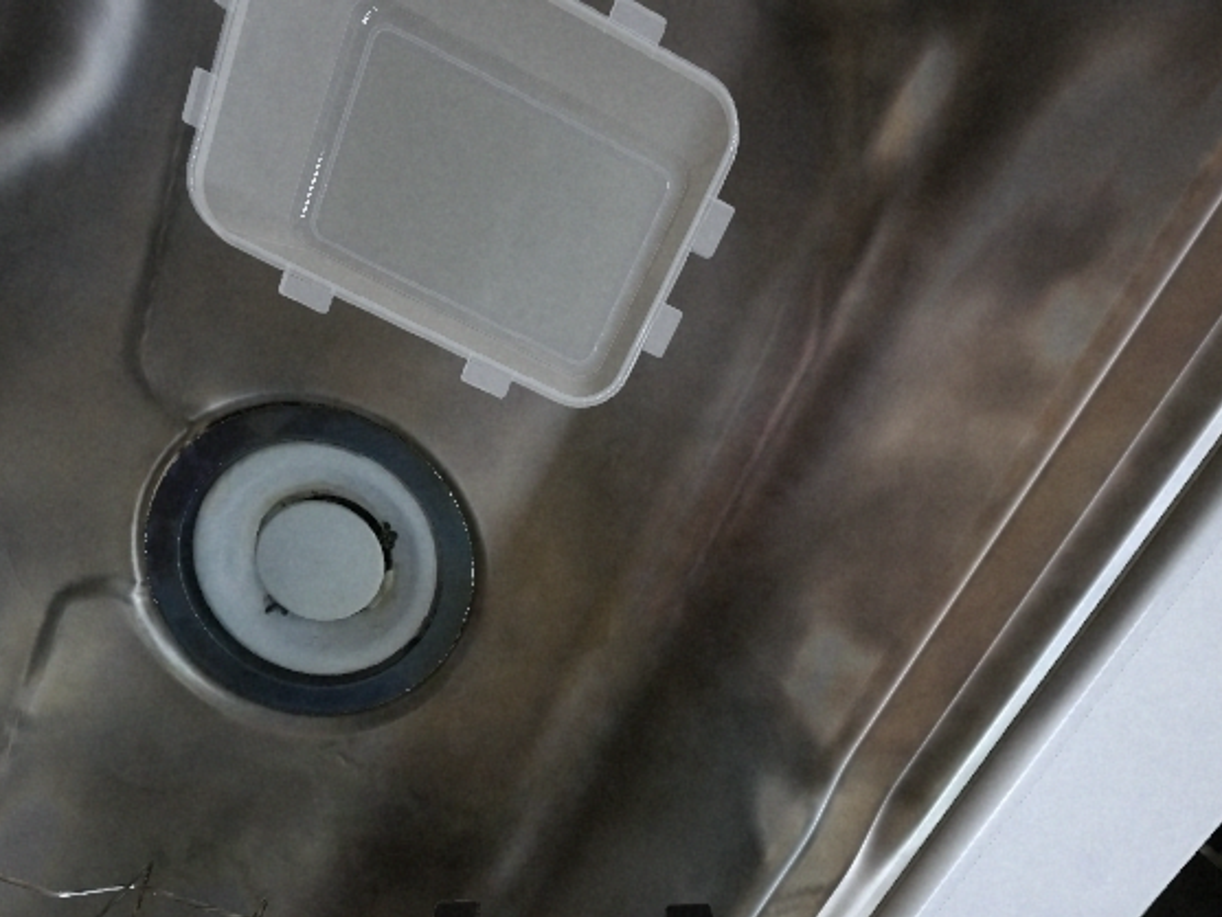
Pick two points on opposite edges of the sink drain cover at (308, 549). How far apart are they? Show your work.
Real size ~ 14.2 cm
Opposite edges: (228, 469), (403, 644)
Apparent size = sqrt((403 - 228)**2 + (644 - 469)**2) = 247 px
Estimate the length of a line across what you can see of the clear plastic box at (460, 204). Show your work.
Real size ~ 19.7 cm
Opposite edges: (193, 204), (725, 204)
Apparent size = 725 - 193 = 532 px
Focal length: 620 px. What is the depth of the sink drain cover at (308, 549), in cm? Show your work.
Depth = focal length * real size / apparent size = 620 * 14.2 / 247 = 35.6 cm
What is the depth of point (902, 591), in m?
0.169
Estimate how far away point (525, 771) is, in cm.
36.4
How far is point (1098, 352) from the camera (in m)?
0.143
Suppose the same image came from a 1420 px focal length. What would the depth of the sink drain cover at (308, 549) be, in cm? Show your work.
Depth = focal length * real size / apparent size = 1420 * 14.2 / 247 = 81.6 cm
